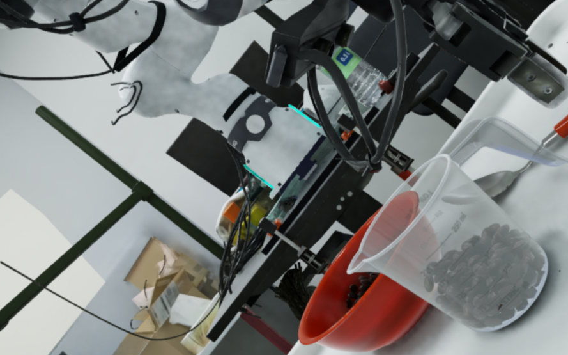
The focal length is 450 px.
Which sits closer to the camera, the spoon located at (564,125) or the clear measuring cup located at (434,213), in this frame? The clear measuring cup.
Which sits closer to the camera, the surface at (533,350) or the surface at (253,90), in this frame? The surface at (533,350).
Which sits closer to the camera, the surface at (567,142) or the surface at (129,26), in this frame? The surface at (567,142).
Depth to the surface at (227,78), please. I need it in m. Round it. Approx. 0.85 meters.
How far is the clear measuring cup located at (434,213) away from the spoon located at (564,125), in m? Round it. Approx. 0.17 meters.
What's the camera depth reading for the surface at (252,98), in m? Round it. Approx. 0.85 meters.
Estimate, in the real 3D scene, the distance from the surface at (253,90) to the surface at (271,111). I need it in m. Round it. Approx. 0.05 meters.
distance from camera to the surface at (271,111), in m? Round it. Approx. 0.85 meters.
